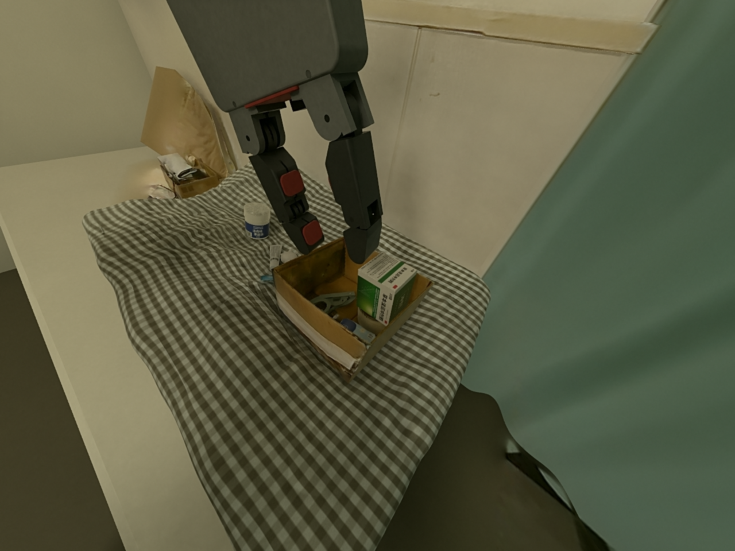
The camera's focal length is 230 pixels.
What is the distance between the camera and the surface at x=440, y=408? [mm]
358 mm
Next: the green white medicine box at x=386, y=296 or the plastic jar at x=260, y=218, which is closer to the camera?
the green white medicine box
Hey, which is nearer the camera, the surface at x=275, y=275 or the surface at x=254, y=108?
the surface at x=254, y=108
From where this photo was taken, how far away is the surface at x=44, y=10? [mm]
929 mm
